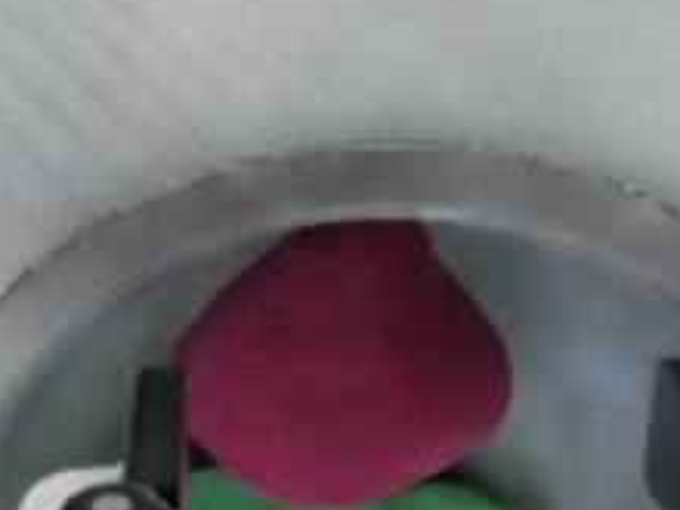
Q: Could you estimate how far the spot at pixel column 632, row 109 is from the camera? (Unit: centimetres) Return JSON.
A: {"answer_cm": 15.5}
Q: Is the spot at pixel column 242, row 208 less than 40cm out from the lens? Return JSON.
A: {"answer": true}
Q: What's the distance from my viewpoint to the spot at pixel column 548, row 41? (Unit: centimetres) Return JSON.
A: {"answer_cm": 15.0}
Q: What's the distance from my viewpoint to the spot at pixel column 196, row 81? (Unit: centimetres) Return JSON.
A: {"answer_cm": 15.0}
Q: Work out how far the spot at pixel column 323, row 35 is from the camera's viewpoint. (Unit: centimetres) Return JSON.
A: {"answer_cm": 14.8}
